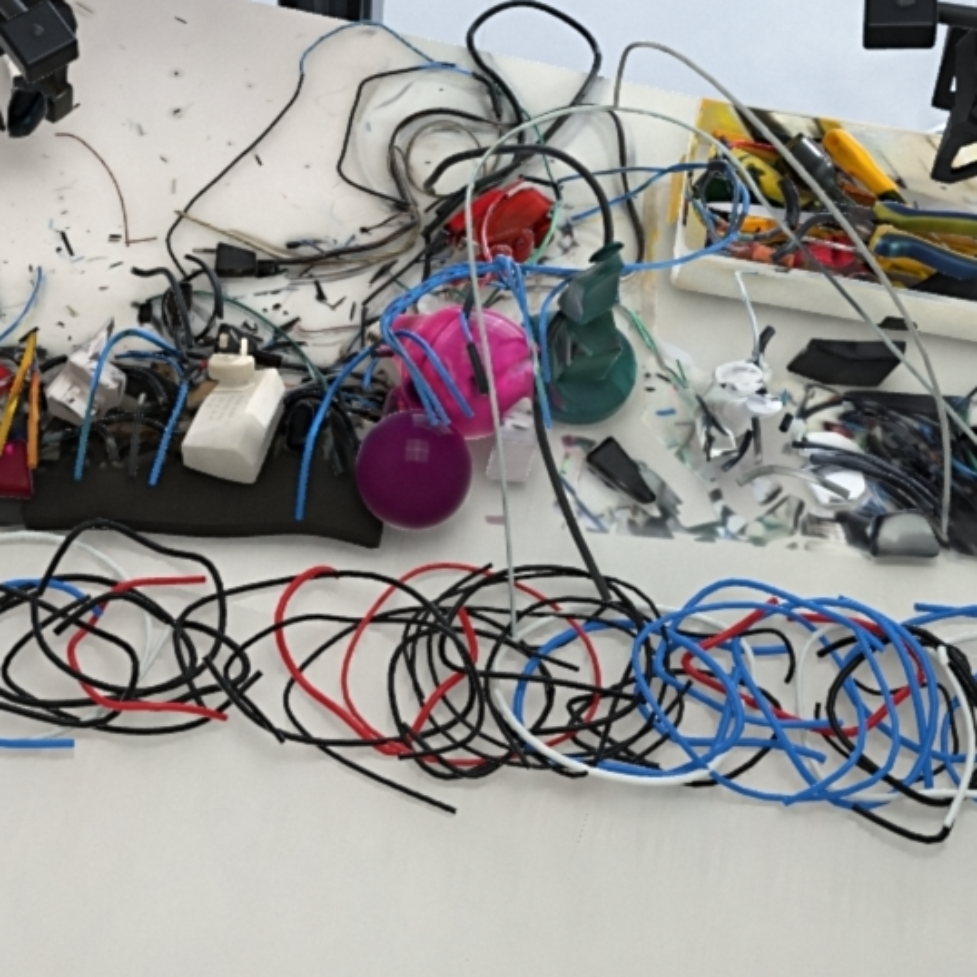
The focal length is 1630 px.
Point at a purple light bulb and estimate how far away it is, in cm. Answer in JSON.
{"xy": [402, 471], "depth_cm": 106.9}
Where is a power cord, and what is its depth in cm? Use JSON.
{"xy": [235, 262], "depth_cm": 122.7}
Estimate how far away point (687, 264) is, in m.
1.186
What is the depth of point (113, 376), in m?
1.146
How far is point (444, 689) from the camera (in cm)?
105.7
